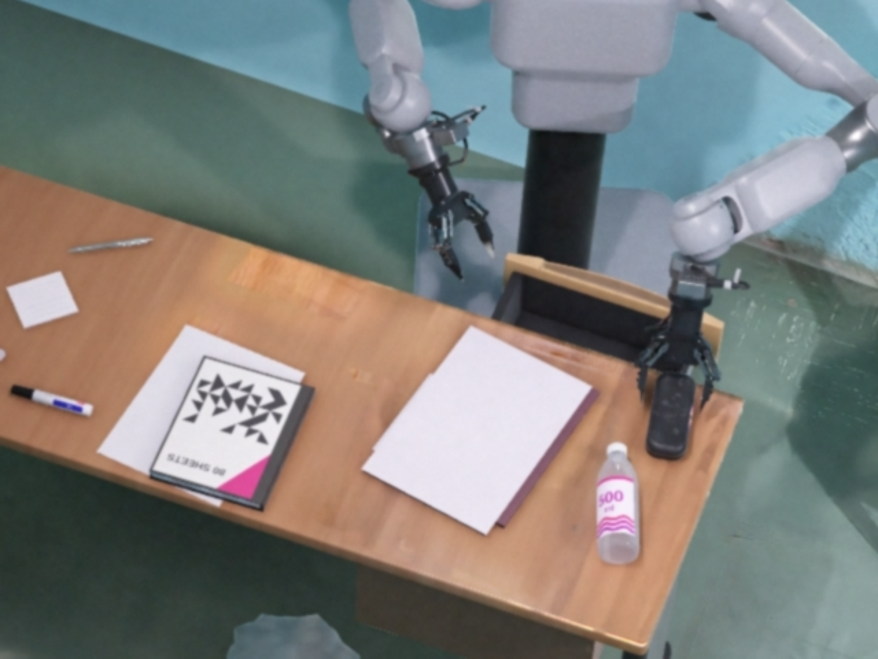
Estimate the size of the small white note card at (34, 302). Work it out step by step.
Physical size: about 8.9 cm
Opposite edges: (15, 308), (69, 291)
Size in pixels = sqrt((69 - 15)^2 + (308 - 291)^2) = 57 px
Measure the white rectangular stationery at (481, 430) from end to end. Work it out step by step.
Physical size: about 24.1 cm
Opposite edges: (420, 387), (542, 474)
Size in pixels = sqrt((542 - 420)^2 + (474 - 387)^2) = 150 px
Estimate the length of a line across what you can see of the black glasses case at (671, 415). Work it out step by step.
Physical size: about 6.3 cm
Opposite edges: (650, 412), (691, 419)
Size in pixels = sqrt((691 - 650)^2 + (419 - 412)^2) = 42 px
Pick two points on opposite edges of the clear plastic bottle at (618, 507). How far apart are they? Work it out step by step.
Physical size: about 6.3 cm
Opposite edges: (596, 507), (638, 507)
Size in pixels = 638 - 596 = 42 px
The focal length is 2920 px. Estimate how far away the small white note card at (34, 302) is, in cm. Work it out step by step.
Distance from the camera = focal length * physical size / size in pixels = 2920 * 8.9 / 57 = 455.9 cm
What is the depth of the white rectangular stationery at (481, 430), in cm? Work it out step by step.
Distance from the camera = focal length * physical size / size in pixels = 2920 * 24.1 / 150 = 469.1 cm
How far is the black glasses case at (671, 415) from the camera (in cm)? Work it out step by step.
Distance from the camera = focal length * physical size / size in pixels = 2920 * 6.3 / 42 = 438.0 cm
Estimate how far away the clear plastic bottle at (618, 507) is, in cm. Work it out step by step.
Distance from the camera = focal length * physical size / size in pixels = 2920 * 6.3 / 42 = 438.0 cm
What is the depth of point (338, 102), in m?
5.82
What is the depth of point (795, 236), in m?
5.61
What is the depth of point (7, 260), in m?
4.62
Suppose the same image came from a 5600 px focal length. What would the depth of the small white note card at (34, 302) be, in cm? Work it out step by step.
Distance from the camera = focal length * physical size / size in pixels = 5600 * 8.9 / 57 = 874.4 cm
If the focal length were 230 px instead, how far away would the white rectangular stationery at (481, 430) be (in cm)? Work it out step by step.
Distance from the camera = focal length * physical size / size in pixels = 230 * 24.1 / 150 = 37.0 cm
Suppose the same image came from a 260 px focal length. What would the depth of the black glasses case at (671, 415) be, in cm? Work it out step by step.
Distance from the camera = focal length * physical size / size in pixels = 260 * 6.3 / 42 = 39.0 cm
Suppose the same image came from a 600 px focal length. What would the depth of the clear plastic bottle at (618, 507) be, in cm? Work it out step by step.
Distance from the camera = focal length * physical size / size in pixels = 600 * 6.3 / 42 = 90.0 cm
